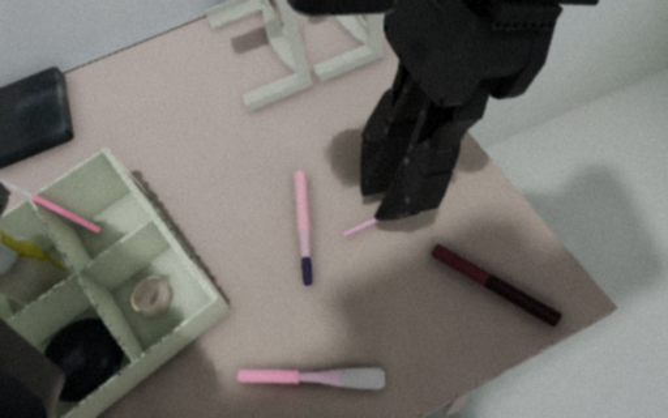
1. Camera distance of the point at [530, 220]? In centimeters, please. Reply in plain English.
About 40 cm.
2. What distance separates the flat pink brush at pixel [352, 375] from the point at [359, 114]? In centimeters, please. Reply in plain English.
~25 cm
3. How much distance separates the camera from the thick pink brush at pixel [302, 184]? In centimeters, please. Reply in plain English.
Approximately 43 cm.
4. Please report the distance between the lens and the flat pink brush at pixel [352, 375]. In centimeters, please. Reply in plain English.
35 cm.
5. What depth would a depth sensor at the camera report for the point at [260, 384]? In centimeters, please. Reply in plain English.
I'd say 36 cm.
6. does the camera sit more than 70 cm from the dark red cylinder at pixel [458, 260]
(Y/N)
N
